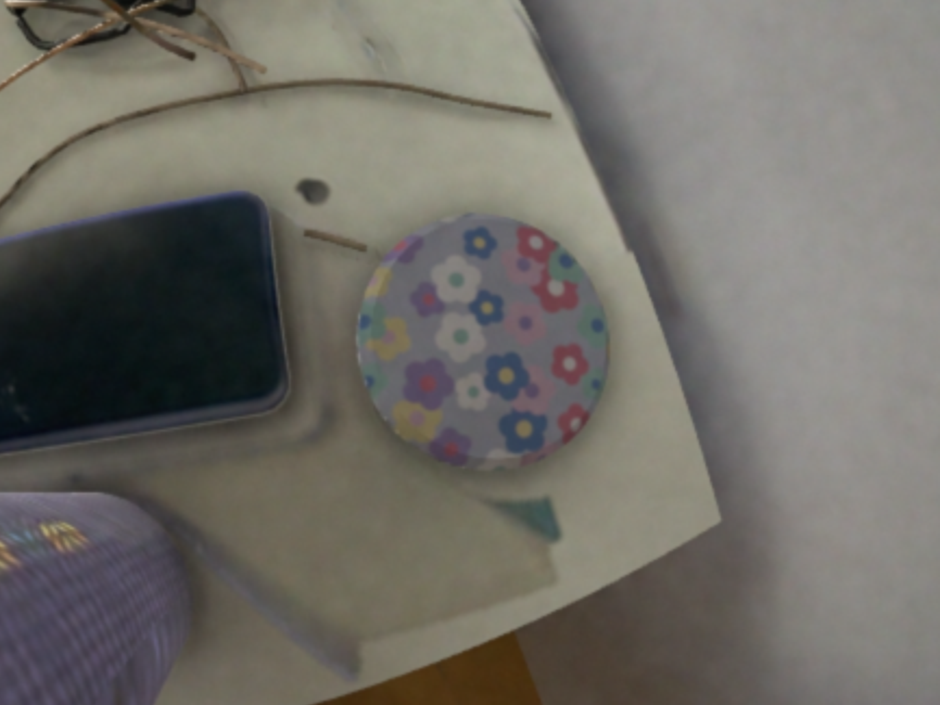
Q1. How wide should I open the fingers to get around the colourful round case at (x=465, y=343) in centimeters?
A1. Approx. 9.2 cm

